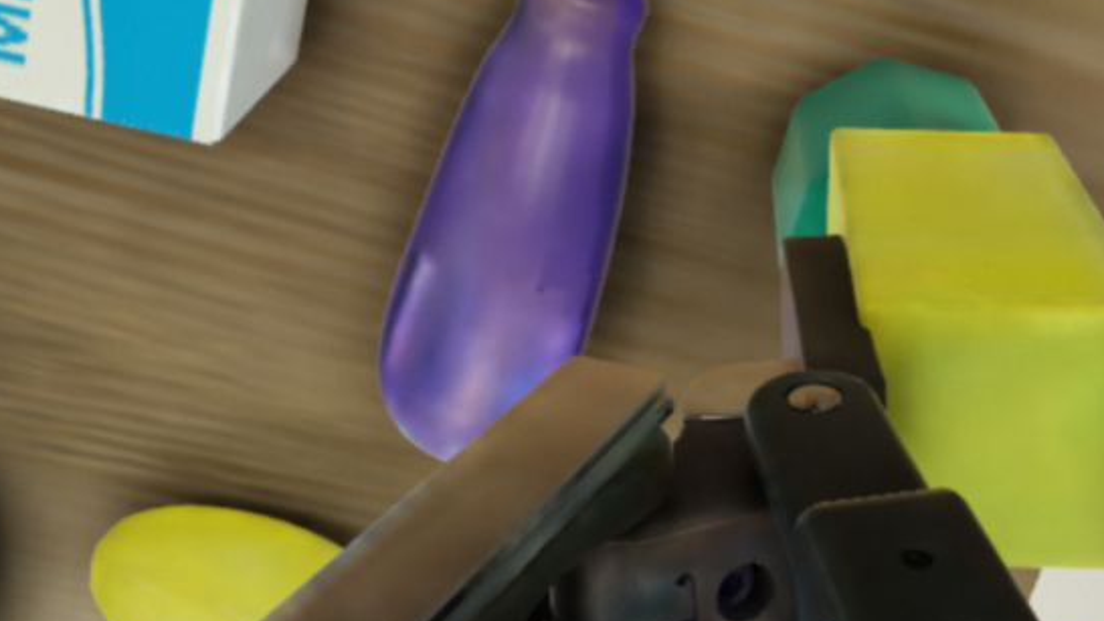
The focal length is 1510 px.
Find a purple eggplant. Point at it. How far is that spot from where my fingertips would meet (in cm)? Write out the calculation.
Where the fingertips would meet: pixel (965, 310), depth ≈ 17.7 cm
Purple eggplant: pixel (518, 278), depth ≈ 22.6 cm
Forward = object depth − fingertip depth = 22.6 − 17.7 = 4.9 cm
Right of the fingertips ≈ -6.0 cm
Down from the fingertips ≈ 0.2 cm
Straight-line distance = √(forward² + right² + down²) = √(4.9² + (-6.0)² + 0.2²) = 7.7 cm
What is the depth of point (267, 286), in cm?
25.7
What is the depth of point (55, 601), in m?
0.274
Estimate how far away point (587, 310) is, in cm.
23.4
